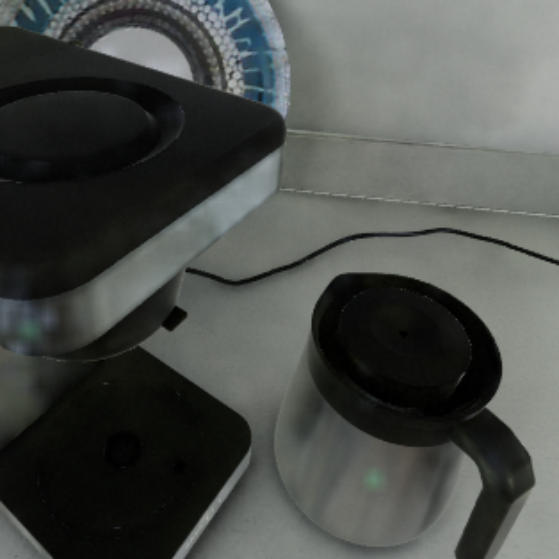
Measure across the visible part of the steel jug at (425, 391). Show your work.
True size ≈ 20.3 cm
Opposite edges: (374, 546), (457, 298)
Apparent size = √((457 - 374)² + (546 - 298)²) = 262 px
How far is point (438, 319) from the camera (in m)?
0.359
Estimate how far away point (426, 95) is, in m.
0.718
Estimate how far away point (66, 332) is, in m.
0.167
